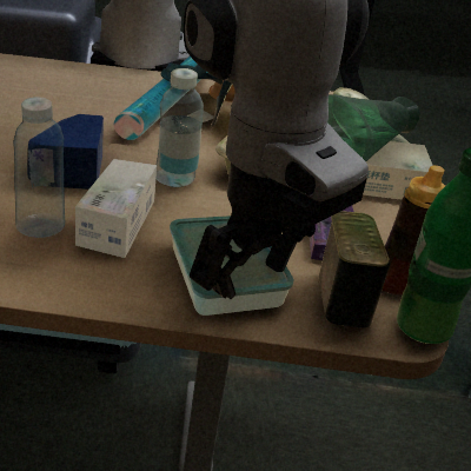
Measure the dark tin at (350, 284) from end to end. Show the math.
Actual size ≈ 12.7 cm
Opposite edges: (342, 325), (365, 214)
Size in the image = √((365 - 342)² + (325 - 214)²) = 113 px
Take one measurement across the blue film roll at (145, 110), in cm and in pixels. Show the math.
Actual size ≈ 4.4 cm
Opposite edges: (137, 100), (155, 122)
Size in the image = √((155 - 137)² + (122 - 100)²) = 28 px
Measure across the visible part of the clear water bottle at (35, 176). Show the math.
Actual size ≈ 5.6 cm
Opposite edges: (14, 177), (63, 176)
Size in the image = √((63 - 14)² + (177 - 176)²) = 49 px
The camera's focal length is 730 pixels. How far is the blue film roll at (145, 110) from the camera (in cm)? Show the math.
Distance = focal length × actual size / size in the image = 730 × 4.4 / 28 = 114.7 cm
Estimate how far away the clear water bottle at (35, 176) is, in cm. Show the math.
Distance = focal length × actual size / size in the image = 730 × 5.6 / 49 = 83.4 cm
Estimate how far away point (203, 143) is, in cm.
110.8
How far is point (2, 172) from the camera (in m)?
0.99
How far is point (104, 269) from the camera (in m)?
0.83
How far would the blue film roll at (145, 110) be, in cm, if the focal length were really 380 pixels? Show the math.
Distance = focal length × actual size / size in the image = 380 × 4.4 / 28 = 59.7 cm
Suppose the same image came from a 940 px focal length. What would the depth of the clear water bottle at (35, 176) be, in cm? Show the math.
Distance = focal length × actual size / size in the image = 940 × 5.6 / 49 = 107.4 cm
